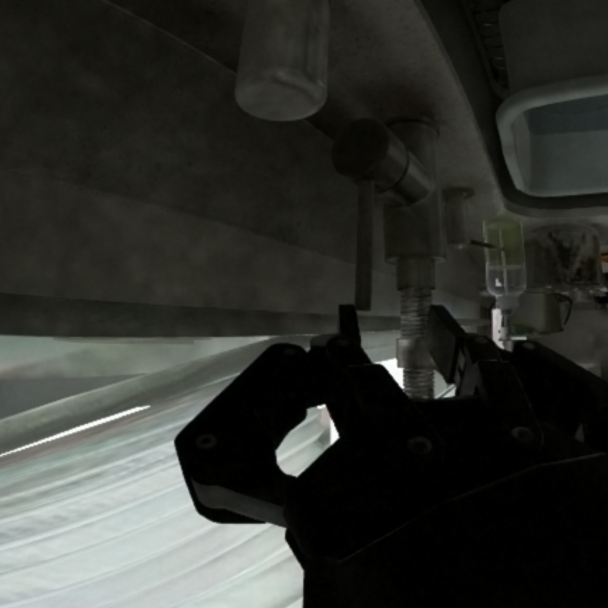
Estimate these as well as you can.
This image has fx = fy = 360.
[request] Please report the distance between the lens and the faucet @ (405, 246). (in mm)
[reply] 253 millimetres
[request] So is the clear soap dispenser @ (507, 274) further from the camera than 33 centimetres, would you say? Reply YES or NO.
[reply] YES
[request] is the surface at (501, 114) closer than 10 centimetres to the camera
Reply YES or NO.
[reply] NO
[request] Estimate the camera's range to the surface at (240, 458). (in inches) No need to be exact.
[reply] 3 inches
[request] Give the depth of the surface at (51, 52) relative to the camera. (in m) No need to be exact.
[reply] 0.11 metres
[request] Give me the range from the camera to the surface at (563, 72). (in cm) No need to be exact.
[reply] 23 centimetres
